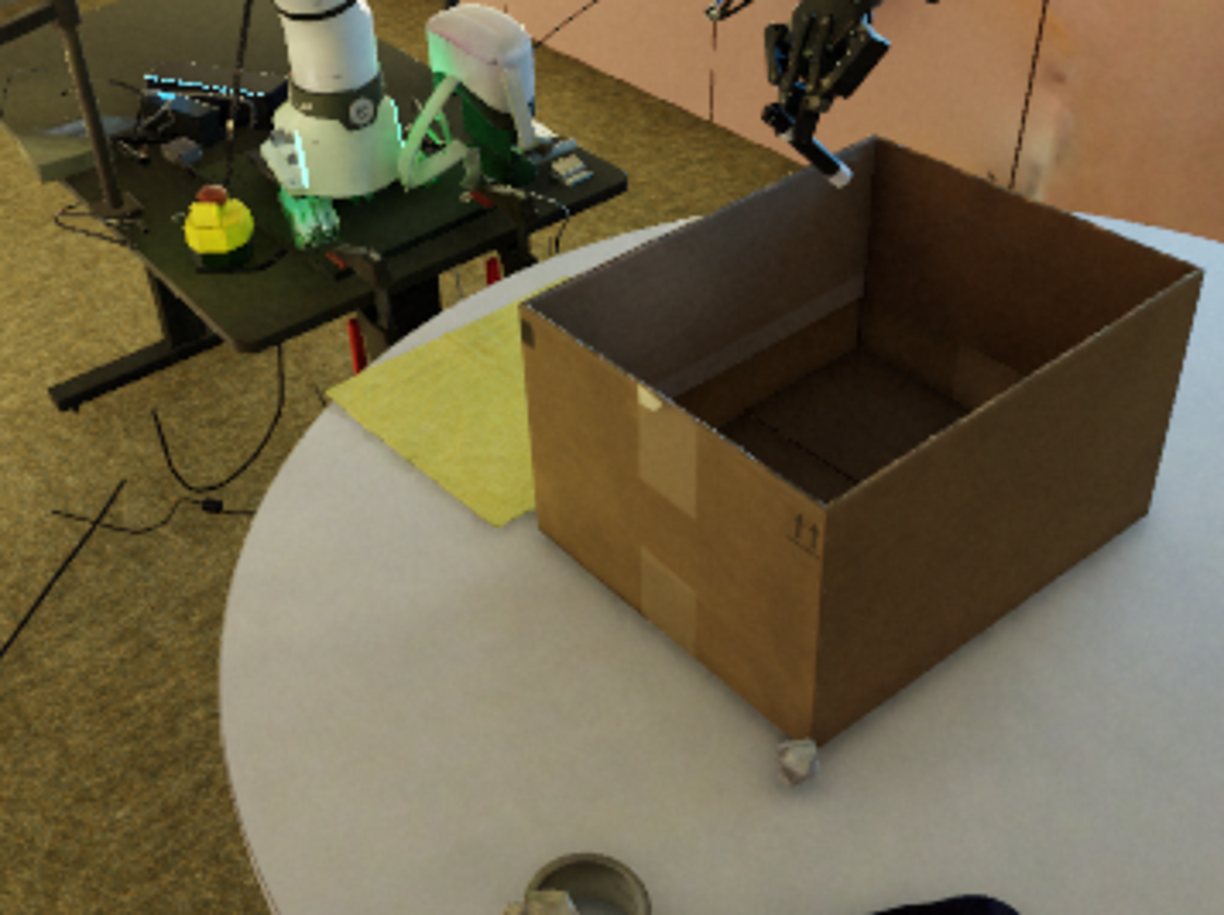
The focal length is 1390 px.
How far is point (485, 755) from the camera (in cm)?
117.2
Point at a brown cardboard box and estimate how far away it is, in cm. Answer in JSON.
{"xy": [845, 371], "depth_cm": 152.1}
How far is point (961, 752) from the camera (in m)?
1.131
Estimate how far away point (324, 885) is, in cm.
108.7
